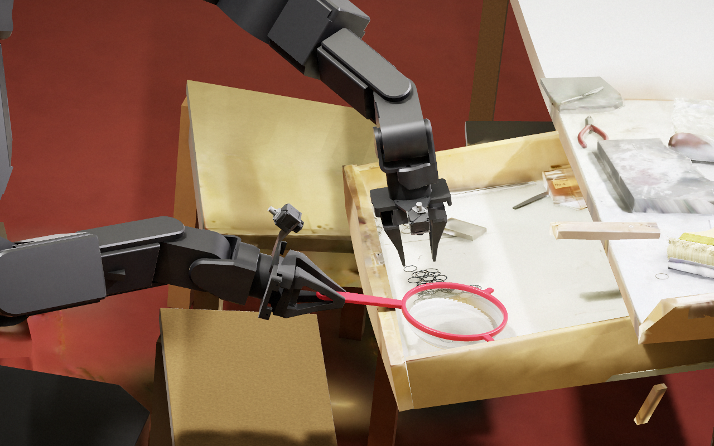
<question>Calculate the distance from the wooden block near <635, 232> to the rectangular block near <461, 231>. In m, please. Number only.</question>
<answer>0.35</answer>
<question>What's the z-distance of the red handled pliers near <601, 133> from the camera? In m, please. Number only.</question>
<answer>3.70</answer>
<question>Less than 4.6 metres from the camera: is that where the rectangular block near <461, 231> is? (Y/N)</question>
<answer>Y</answer>
